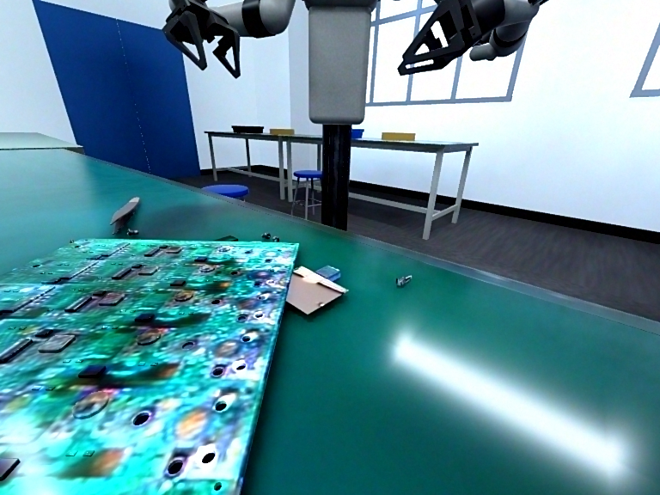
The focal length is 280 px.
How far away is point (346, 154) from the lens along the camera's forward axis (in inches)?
38.23

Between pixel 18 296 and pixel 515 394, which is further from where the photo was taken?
pixel 18 296

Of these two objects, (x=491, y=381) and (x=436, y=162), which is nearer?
(x=491, y=381)

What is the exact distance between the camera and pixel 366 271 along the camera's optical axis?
17.0 centimetres

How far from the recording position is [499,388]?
94 mm

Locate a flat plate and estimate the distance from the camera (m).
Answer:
(303, 285), 0.143 m

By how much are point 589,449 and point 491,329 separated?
0.05m

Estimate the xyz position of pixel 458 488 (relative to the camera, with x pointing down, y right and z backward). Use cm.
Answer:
(5.8, 3.1, -6.7)

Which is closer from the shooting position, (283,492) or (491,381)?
(283,492)

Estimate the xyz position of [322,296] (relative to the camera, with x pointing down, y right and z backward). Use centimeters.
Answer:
(2.3, -0.4, -13.5)

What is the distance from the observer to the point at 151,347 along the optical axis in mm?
99

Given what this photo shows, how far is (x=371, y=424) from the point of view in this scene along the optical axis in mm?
81

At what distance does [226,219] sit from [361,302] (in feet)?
0.56

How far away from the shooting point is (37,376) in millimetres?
87

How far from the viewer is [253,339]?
0.10m

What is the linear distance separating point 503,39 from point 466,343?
0.73 meters

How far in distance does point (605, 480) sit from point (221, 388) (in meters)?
0.10

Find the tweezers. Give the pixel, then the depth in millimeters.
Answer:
(123, 218), 245 millimeters

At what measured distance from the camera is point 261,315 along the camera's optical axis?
0.12 meters
